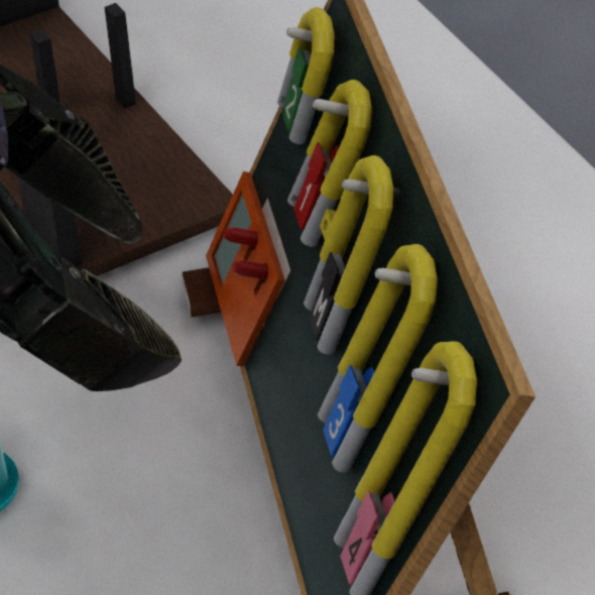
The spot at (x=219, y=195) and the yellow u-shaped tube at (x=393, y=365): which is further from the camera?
The spot at (x=219, y=195).
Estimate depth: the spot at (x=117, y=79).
1.23 metres.
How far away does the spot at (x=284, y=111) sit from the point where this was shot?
1.02 metres.
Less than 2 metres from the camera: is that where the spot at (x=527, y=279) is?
Yes.
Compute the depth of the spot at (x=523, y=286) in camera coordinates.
1.11 metres.
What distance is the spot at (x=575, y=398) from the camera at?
1.04 metres.
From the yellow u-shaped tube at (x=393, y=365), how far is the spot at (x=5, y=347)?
0.33 metres.
